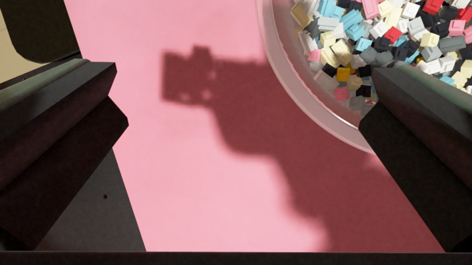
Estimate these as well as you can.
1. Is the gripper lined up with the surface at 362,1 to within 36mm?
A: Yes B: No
B
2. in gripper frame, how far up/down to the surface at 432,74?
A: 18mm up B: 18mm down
B
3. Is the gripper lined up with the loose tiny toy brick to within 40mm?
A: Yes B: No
B
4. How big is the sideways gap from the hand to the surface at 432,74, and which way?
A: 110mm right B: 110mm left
A
